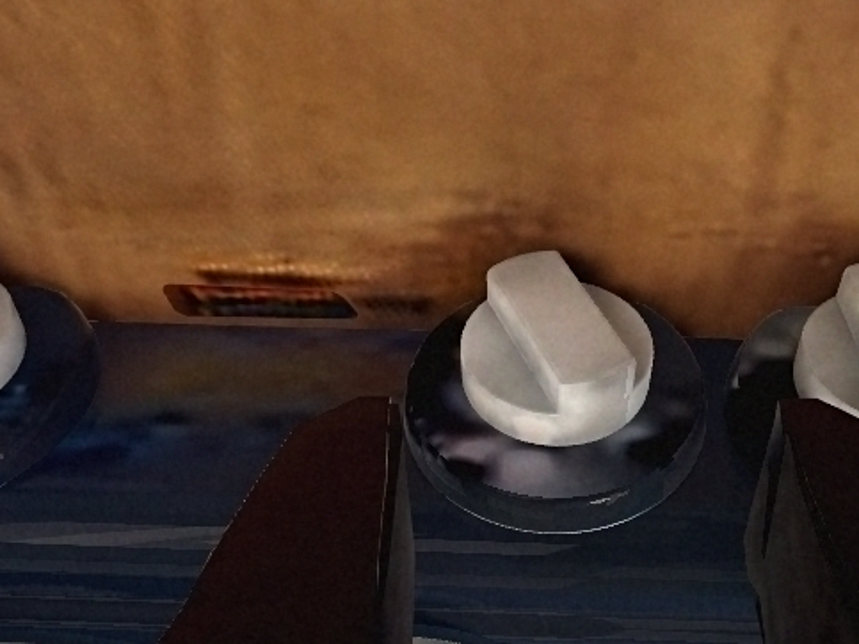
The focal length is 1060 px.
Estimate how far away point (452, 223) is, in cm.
15.5
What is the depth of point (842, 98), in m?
0.137
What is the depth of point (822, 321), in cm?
15.1
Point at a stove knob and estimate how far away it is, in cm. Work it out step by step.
Pixel: (523, 381)
Opposite edges: (478, 306), (633, 417)
Size in the image = √((633 − 478)² + (417 − 306)²) = 191 px
Actual size ≈ 2.8 cm
Distance = focal length × actual size ÷ size in the image = 1060 × 2.8 ÷ 191 = 15.5 cm
